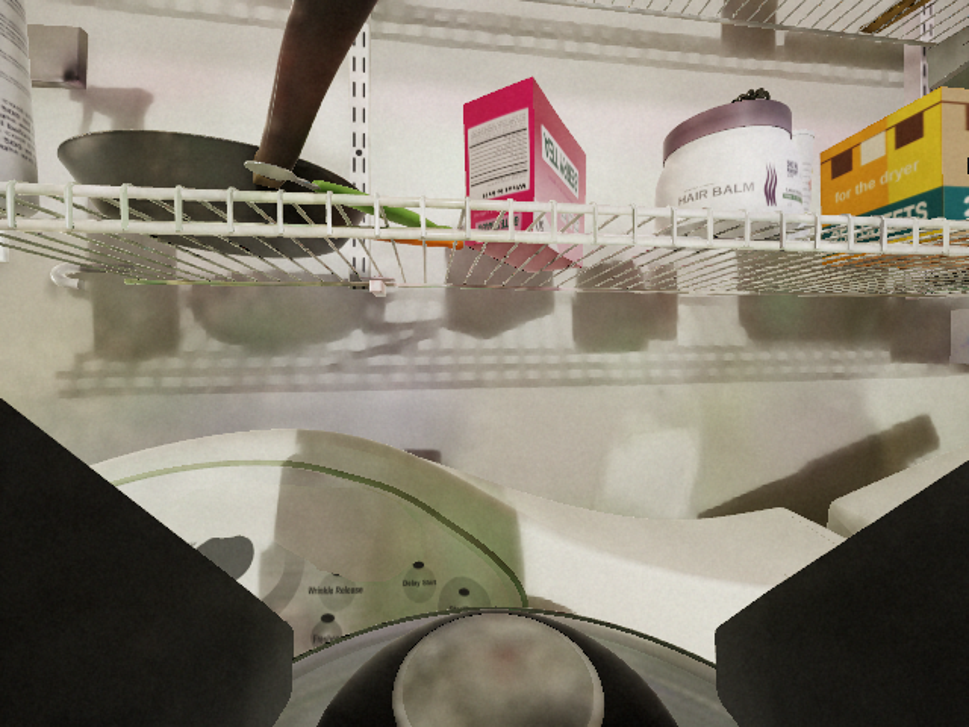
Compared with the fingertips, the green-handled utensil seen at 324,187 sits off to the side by nine centimetres to the left.
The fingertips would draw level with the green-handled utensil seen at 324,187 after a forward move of fifteen centimetres.
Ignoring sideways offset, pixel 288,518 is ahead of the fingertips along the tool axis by eighteen centimetres.
